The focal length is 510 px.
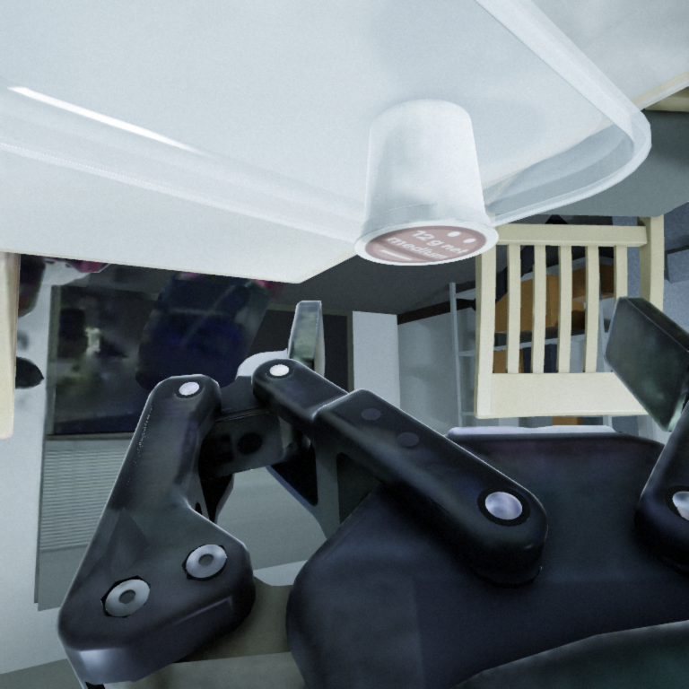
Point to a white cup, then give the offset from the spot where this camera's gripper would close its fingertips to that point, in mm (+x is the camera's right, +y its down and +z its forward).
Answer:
[423, 207], offset (-12, -31, -5)

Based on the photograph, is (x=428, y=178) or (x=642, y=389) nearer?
(x=642, y=389)

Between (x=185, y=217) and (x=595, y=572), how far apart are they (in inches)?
10.31

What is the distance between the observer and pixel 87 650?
5.9 centimetres

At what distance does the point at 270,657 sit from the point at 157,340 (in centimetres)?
159.5

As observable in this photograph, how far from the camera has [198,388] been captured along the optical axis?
0.10 m

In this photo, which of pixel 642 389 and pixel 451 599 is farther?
pixel 642 389

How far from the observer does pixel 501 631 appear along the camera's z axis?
6.1 cm

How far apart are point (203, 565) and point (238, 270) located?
0.34 m

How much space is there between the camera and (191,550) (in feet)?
0.23

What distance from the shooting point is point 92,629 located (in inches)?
2.38

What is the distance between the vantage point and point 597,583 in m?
0.07

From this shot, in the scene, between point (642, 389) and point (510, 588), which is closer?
point (510, 588)

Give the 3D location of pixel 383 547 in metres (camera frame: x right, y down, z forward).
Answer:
(0.006, 0.029, 0.072)

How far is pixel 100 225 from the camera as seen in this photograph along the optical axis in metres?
0.29

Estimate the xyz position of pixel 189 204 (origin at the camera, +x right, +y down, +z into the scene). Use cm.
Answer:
(-7.9, -7.1, 26.0)

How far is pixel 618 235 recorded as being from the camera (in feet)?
3.66

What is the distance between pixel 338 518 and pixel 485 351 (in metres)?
1.03
